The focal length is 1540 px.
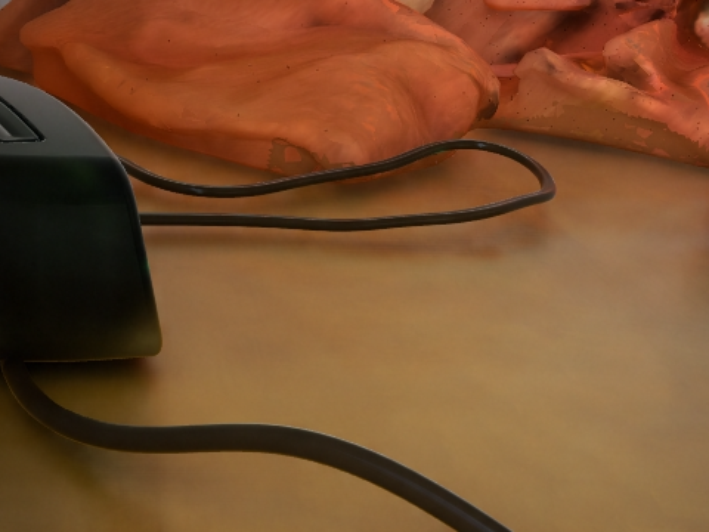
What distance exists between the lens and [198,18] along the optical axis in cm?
55.1

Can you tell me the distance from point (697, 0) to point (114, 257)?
446 millimetres

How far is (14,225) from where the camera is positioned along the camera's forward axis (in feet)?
0.891

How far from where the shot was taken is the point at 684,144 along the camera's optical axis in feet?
1.975

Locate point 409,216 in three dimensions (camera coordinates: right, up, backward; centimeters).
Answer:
(1.5, 1.3, -41.4)

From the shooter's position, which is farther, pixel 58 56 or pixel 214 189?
pixel 58 56

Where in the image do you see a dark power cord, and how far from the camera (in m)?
(148, 442), 0.235 m

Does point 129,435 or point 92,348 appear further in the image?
point 92,348

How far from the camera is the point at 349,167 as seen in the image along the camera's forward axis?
18.41 inches

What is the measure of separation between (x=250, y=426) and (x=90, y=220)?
0.071m

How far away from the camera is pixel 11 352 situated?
10.88 inches

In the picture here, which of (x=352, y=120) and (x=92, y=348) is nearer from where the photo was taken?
(x=92, y=348)

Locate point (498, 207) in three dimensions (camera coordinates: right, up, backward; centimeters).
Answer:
(4.0, 1.6, -43.1)

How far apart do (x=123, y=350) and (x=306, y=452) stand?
3.11 inches

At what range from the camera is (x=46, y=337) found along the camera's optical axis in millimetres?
278

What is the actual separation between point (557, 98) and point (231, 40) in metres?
0.142

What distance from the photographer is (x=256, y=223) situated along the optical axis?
40.3 cm

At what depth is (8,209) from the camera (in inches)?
10.66
